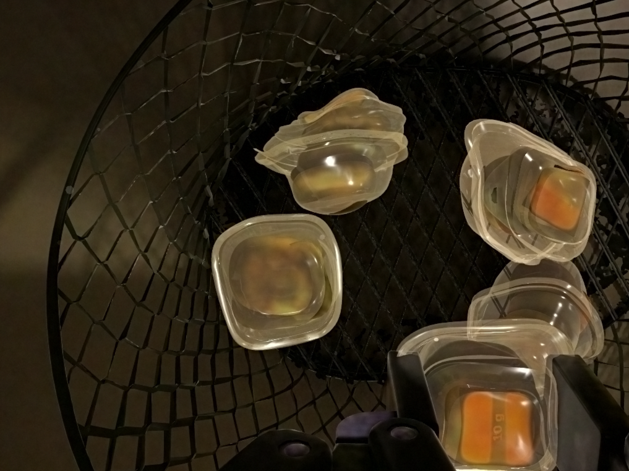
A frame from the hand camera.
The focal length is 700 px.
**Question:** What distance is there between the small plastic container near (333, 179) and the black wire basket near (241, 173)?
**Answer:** Roughly 5.0 centimetres in a straight line.

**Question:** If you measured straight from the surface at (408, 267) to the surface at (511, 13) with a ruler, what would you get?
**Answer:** ~9.6 centimetres

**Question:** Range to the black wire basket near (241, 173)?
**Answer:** Its depth is about 24.0 centimetres.

